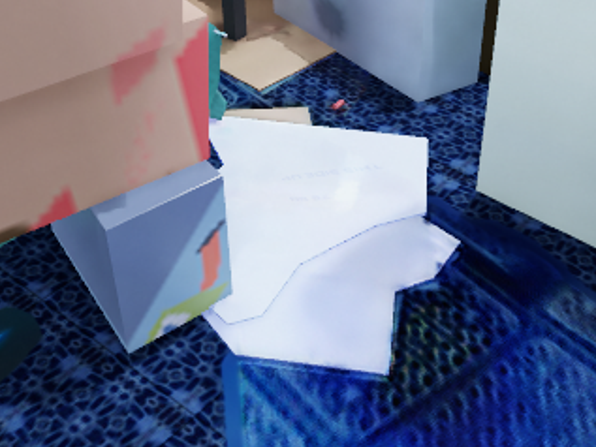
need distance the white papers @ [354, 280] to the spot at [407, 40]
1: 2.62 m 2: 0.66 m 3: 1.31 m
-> 2
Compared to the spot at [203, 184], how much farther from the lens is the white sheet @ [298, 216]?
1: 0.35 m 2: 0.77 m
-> 1
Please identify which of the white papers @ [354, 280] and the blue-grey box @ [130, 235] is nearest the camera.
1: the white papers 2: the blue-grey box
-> 2
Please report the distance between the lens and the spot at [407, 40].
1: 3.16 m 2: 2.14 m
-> 2
